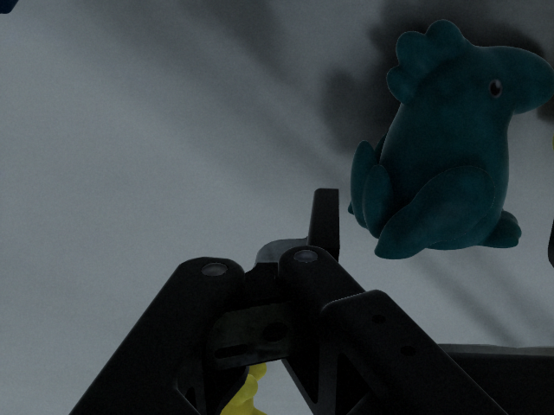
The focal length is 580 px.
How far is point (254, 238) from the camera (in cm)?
28.0
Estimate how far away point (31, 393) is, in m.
0.453
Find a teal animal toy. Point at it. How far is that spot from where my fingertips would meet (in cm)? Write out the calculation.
Where the fingertips would meet: pixel (441, 212), depth ≈ 17.1 cm
Teal animal toy: pixel (455, 156), depth ≈ 17.4 cm
Forward = object depth − fingertip depth = 17.4 − 17.1 = 0.3 cm
Right of the fingertips ≈ 0.5 cm
Down from the fingertips ≈ -1.7 cm
Distance = √(forward² + right² + down²) = √(0.3² + 0.5² + (-1.7)²) = 1.8 cm
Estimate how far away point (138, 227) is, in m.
0.276
